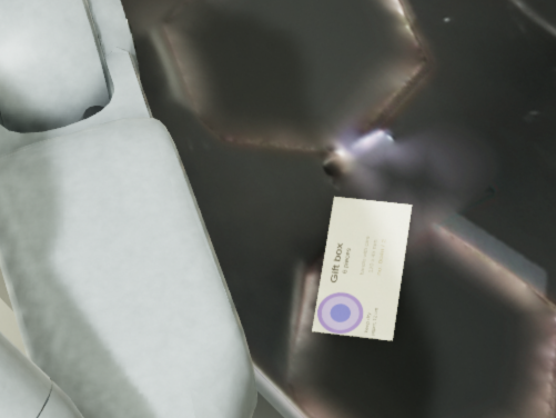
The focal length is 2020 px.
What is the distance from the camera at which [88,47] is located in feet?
3.262

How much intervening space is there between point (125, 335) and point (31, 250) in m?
0.064

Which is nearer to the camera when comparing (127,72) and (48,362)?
(48,362)

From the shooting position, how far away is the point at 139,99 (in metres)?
0.994

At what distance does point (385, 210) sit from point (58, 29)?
1.031 feet

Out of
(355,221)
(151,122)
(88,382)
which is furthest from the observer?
(355,221)

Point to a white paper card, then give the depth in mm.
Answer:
(377,259), 1220 mm

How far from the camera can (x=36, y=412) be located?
2.586 ft

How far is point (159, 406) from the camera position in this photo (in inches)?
34.93

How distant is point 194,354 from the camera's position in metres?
0.899

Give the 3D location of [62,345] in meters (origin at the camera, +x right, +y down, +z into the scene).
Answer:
(-0.096, 0.061, 0.903)

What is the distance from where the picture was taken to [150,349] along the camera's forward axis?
0.900 metres

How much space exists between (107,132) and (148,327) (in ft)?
0.364

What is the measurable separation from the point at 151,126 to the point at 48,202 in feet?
0.217

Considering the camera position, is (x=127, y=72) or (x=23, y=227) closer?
(x=23, y=227)

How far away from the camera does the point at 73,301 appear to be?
2.998ft

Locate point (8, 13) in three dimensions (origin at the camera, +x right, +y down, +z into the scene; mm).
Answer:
(-132, -95, 990)

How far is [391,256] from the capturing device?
1221 millimetres
